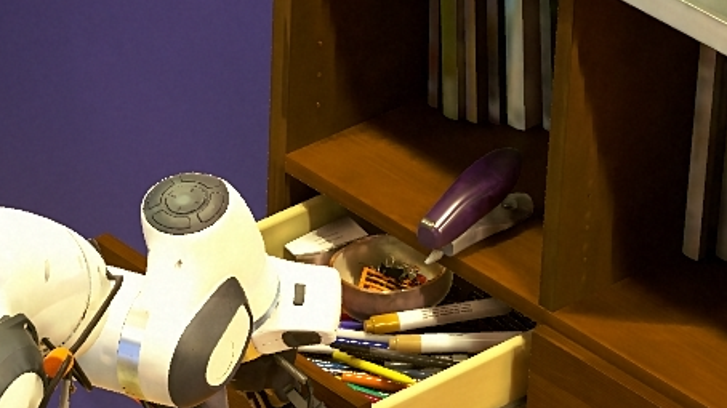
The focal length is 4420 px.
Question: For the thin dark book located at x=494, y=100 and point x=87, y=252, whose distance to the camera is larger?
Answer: thin dark book located at x=494, y=100

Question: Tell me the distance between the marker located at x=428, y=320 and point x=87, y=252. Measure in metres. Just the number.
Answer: 0.75

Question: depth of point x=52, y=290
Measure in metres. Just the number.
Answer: 3.19

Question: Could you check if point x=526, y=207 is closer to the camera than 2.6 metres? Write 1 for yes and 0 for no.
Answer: 0

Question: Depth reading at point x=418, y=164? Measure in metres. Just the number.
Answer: 4.01

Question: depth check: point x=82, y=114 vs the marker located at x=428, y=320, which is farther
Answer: point x=82, y=114

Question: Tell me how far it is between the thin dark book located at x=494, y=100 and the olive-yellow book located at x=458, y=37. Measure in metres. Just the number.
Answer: 0.07

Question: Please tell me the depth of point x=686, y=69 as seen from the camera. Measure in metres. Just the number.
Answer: 3.79

